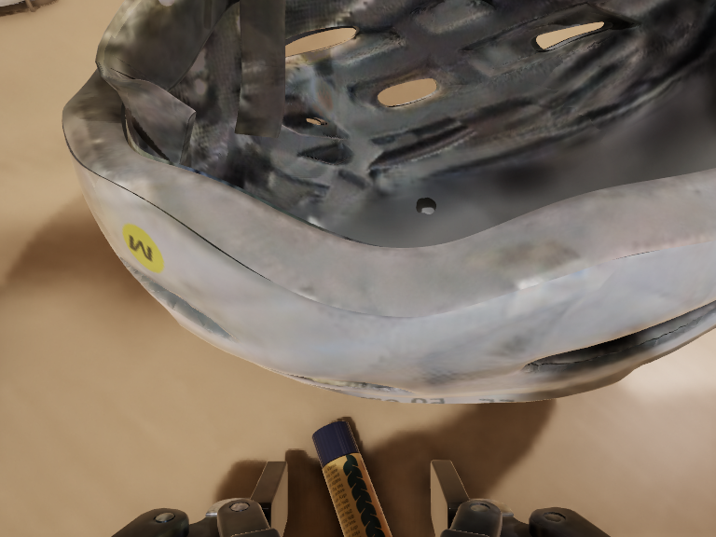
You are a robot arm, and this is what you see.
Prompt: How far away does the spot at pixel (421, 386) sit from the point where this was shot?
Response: 14.1 cm

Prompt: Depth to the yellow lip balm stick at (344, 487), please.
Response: 18.6 cm

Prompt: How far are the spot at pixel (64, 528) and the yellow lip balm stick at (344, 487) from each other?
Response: 10.4 cm

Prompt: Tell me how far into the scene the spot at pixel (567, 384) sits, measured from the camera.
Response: 14.4 cm

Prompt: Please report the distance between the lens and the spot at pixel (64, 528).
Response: 19.2 cm

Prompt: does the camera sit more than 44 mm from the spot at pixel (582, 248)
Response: Yes

